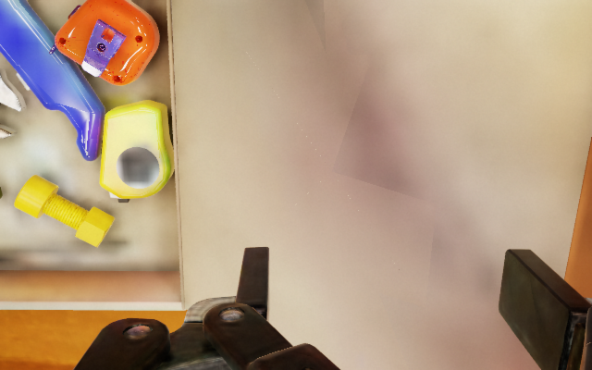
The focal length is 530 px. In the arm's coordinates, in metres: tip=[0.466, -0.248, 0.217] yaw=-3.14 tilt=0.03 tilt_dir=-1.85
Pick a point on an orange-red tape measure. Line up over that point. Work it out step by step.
Orange-red tape measure: at (87, 38)
Going straight down, the gripper lands at: (336, 175)
Error right in the image ≈ -0.155 m
Error up in the image ≈ 0.068 m
Image right, in the arm's axes = (cos(yaw), sin(yaw)) = (cos(-3.14), sin(-3.14)) = (-1.000, -0.002)
Image up, in the arm's axes = (-sin(yaw), cos(yaw)) = (0.002, -1.000)
Move = error right × image right + error up × image up = -0.155 × (-1.000, -0.002) + 0.068 × (0.002, -1.000) = (0.155, -0.068) m
New position = tip + move = (0.466, -0.248) + (0.155, -0.068) = (0.621, -0.316) m
Distance to move = √(0.155² + (-0.068)²) = 0.169 m
Lined up already (within 0.02 m)? 0.169 ≥ 0.02, so no
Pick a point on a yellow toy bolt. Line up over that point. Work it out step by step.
Yellow toy bolt: at (32, 198)
Going straight down, the gripper lands at: (336, 175)
Error right in the image ≈ -0.207 m
Error up in the image ≈ -0.043 m
Image right, in the arm's axes = (cos(yaw), sin(yaw)) = (cos(-3.14), sin(-3.14)) = (-1.000, -0.002)
Image up, in the arm's axes = (-sin(yaw), cos(yaw)) = (0.002, -1.000)
Move = error right × image right + error up × image up = -0.207 × (-1.000, -0.002) + (-0.043) × (0.002, -1.000) = (0.207, 0.043) m
New position = tip + move = (0.466, -0.248) + (0.207, 0.043) = (0.673, -0.205) m
Distance to move = √(0.207² + 0.043²) = 0.211 m
Lined up already (within 0.02 m)? 0.211 ≥ 0.02, so no
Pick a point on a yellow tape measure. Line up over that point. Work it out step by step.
Yellow tape measure: at (135, 175)
Going straight down, the gripper lands at: (336, 175)
Error right in the image ≈ -0.133 m
Error up in the image ≈ -0.025 m
Image right, in the arm's axes = (cos(yaw), sin(yaw)) = (cos(-3.14), sin(-3.14)) = (-1.000, -0.002)
Image up, in the arm's axes = (-sin(yaw), cos(yaw)) = (0.002, -1.000)
Move = error right × image right + error up × image up = -0.133 × (-1.000, -0.002) + (-0.025) × (0.002, -1.000) = (0.133, 0.025) m
New position = tip + move = (0.466, -0.248) + (0.133, 0.025) = (0.599, -0.223) m
Distance to move = √(0.133² + 0.025²) = 0.135 m
Lined up already (within 0.02 m)? 0.135 ≥ 0.02, so no
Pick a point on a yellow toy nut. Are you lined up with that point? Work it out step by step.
Yellow toy nut: at (100, 226)
Going straight down, the gripper lands at: (336, 175)
Error right in the image ≈ -0.162 m
Error up in the image ≈ -0.066 m
Image right, in the arm's axes = (cos(yaw), sin(yaw)) = (cos(-3.14), sin(-3.14)) = (-1.000, -0.002)
Image up, in the arm's axes = (-sin(yaw), cos(yaw)) = (0.002, -1.000)
Move = error right × image right + error up × image up = -0.162 × (-1.000, -0.002) + (-0.066) × (0.002, -1.000) = (0.162, 0.066) m
New position = tip + move = (0.466, -0.248) + (0.162, 0.066) = (0.628, -0.182) m
Distance to move = √(0.162² + 0.066²) = 0.175 m
Lined up (within 0.02 m)? 0.175 ≥ 0.02, so no
